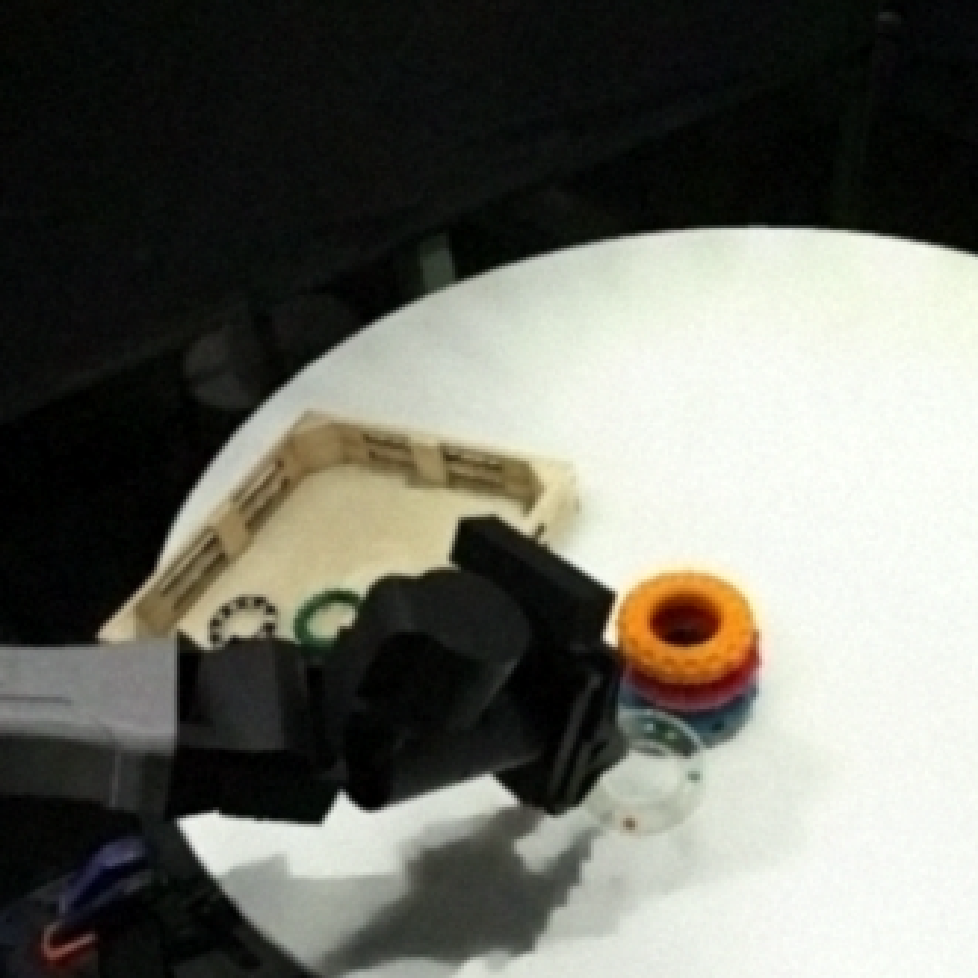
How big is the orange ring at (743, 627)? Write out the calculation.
Physical size ≈ 8.7 cm
Opposite edges: (617, 626), (756, 626)
Apparent size = 756 − 617 = 139 px
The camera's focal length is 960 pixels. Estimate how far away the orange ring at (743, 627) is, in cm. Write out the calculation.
Distance = focal length × physical size ÷ apparent size = 960 × 8.7 ÷ 139 = 60.1 cm
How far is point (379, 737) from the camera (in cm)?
43.8
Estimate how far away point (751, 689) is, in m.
0.643
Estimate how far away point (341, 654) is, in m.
0.439
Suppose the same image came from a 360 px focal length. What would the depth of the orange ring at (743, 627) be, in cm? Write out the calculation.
Distance = focal length × physical size ÷ apparent size = 360 × 8.7 ÷ 139 = 22.5 cm
